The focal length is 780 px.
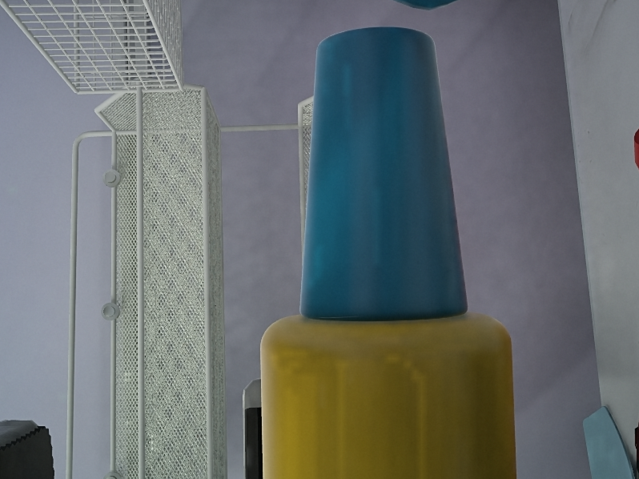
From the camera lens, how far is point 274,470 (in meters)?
0.07

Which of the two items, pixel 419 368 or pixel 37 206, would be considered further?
pixel 37 206

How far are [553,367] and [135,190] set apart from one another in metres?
0.40

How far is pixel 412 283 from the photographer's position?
0.235 feet

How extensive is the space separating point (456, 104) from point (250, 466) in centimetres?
59.2

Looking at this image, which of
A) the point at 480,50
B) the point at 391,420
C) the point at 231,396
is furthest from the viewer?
the point at 480,50

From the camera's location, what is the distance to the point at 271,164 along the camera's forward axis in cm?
71.0

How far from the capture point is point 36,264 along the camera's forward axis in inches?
27.03

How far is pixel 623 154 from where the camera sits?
565 millimetres

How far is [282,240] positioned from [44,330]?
224 millimetres

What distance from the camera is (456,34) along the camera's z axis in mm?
736

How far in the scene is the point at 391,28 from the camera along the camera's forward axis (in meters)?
0.07

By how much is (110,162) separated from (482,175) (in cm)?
34.0

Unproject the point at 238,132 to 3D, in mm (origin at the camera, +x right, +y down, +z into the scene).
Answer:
(-75, -98, 712)

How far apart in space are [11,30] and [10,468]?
72.6cm

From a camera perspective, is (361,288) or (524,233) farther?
(524,233)

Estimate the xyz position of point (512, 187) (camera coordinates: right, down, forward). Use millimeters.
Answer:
(177, -48, 721)

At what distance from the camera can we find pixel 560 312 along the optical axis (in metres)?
0.71

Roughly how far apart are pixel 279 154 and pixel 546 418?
0.34m

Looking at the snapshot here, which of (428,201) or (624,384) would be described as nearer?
(428,201)

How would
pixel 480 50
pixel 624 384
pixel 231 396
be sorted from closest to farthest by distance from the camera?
pixel 624 384 < pixel 231 396 < pixel 480 50

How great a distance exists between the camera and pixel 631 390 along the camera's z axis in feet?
1.89

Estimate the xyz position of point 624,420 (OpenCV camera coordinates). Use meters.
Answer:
(0.227, 0.134, 0.590)
